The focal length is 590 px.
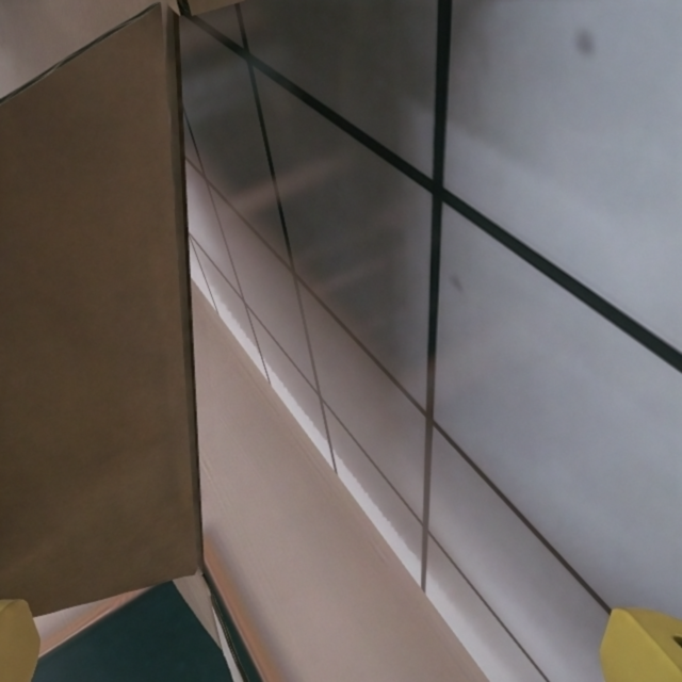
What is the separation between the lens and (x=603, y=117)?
92 millimetres

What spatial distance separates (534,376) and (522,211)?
44mm

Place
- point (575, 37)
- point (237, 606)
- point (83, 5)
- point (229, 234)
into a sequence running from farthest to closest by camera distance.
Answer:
point (237, 606) > point (229, 234) > point (83, 5) > point (575, 37)

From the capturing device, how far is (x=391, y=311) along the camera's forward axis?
0.199 meters

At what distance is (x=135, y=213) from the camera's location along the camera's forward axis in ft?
0.316

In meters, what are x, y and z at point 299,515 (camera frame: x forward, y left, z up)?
(0.455, 0.032, -0.135)

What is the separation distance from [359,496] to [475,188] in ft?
0.977

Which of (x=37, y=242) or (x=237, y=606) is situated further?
(x=237, y=606)

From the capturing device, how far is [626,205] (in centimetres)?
9.6

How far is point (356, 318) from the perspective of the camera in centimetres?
23.1

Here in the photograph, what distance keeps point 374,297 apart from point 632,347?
10.6cm

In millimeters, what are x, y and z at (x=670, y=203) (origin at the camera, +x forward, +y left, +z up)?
(89, -50, 21)

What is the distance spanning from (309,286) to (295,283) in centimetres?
1.9

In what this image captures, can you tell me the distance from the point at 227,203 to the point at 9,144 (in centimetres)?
24.3

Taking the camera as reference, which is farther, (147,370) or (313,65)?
(313,65)

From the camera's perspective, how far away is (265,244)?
0.292 meters

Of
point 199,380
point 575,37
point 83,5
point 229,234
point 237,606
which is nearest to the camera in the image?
point 575,37

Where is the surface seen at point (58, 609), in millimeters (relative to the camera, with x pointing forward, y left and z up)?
(150, 72, -68)

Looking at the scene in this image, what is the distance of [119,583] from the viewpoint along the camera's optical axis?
159 millimetres

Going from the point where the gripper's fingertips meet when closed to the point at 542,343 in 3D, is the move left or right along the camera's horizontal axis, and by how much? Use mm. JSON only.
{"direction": "right", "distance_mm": 50}

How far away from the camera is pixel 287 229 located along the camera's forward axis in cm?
25.2

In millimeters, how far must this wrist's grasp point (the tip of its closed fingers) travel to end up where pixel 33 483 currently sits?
66

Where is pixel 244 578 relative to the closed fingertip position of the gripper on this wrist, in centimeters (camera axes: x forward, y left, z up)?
(33.4, 6.7, -12.8)

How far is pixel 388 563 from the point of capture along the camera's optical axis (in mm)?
425

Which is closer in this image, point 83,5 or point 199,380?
point 83,5

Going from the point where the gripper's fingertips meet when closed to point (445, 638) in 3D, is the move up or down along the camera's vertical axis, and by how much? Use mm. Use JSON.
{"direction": "down", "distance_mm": 153}

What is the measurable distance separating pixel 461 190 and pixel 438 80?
0.024 metres
